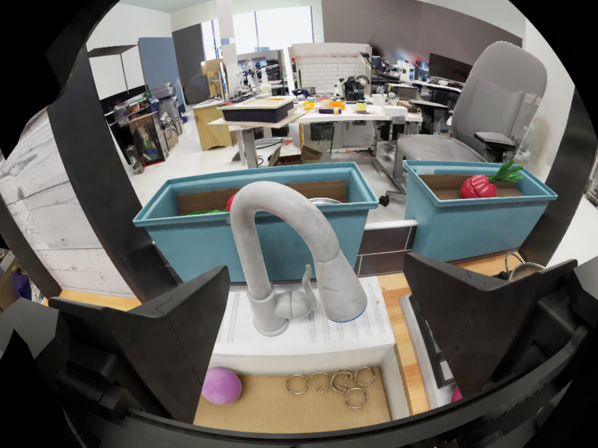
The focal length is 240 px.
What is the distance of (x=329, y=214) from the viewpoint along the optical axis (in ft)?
0.755

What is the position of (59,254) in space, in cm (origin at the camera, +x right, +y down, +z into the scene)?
(-43.3, 5.4, 27.2)

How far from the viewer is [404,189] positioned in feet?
5.427

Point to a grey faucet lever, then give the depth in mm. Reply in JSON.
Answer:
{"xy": [298, 305], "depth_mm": 261}

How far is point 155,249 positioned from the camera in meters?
0.304

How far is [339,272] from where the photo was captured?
15.2 centimetres

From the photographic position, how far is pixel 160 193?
0.278 m

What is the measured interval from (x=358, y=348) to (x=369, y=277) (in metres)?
0.119

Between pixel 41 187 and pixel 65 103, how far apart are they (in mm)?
172

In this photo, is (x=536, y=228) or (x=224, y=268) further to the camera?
(x=536, y=228)

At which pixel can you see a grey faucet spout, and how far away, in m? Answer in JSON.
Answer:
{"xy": [309, 223], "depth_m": 0.140}

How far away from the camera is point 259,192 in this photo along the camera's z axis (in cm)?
14.9

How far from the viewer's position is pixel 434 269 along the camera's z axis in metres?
0.082

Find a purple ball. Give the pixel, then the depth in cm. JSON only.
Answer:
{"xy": [214, 391], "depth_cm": 26.2}

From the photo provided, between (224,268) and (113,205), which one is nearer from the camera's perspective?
(224,268)

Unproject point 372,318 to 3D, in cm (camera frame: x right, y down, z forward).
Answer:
(10.1, 12.9, 29.8)

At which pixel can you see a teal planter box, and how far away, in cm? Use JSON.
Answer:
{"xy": [475, 217], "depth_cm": 24.1}

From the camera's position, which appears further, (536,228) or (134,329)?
(536,228)

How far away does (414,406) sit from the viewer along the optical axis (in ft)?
0.634

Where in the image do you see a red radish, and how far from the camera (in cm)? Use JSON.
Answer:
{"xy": [471, 190], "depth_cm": 25.3}

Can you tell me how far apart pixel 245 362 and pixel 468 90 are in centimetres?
148.9

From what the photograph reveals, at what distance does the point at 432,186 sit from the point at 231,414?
45.0cm
